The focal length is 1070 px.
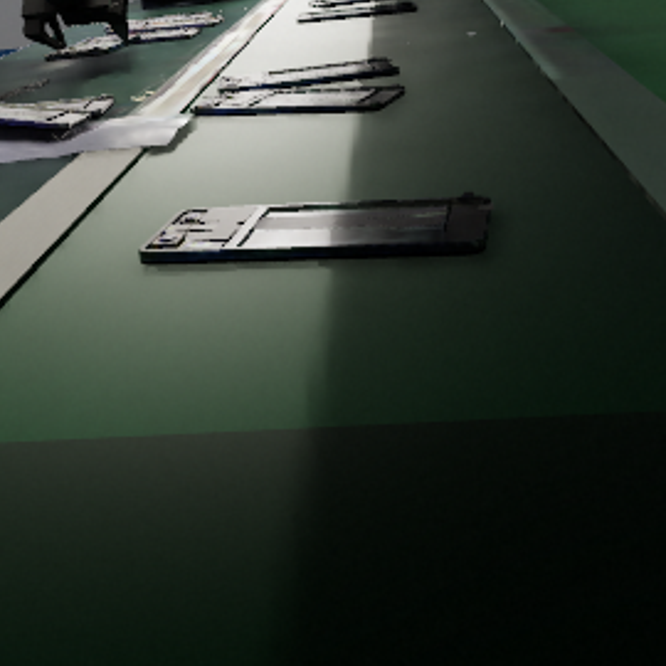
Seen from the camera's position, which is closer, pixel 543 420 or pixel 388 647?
pixel 388 647

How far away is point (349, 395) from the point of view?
35.7cm

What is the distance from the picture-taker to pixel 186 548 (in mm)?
278

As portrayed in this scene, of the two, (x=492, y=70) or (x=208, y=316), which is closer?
(x=208, y=316)

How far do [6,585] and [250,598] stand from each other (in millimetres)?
65

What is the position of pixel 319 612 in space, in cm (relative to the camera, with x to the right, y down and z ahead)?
(-0.3, 6.5, 24.8)

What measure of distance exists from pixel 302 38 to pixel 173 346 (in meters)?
0.978

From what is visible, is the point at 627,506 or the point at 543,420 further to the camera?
the point at 543,420

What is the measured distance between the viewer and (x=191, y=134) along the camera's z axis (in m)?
0.810

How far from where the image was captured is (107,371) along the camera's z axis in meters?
0.394

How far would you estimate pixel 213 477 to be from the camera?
1.025ft

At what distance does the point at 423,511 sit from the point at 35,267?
0.981ft

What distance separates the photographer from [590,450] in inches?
12.22

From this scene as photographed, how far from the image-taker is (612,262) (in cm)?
45.7

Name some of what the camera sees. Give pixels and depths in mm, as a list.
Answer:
- rectangular electronic assembly [205,235]: 525 mm

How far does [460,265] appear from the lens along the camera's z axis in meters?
0.472

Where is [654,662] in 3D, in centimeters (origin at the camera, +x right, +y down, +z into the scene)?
(6.6, 6.8, 22.5)

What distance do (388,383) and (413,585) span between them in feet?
0.381
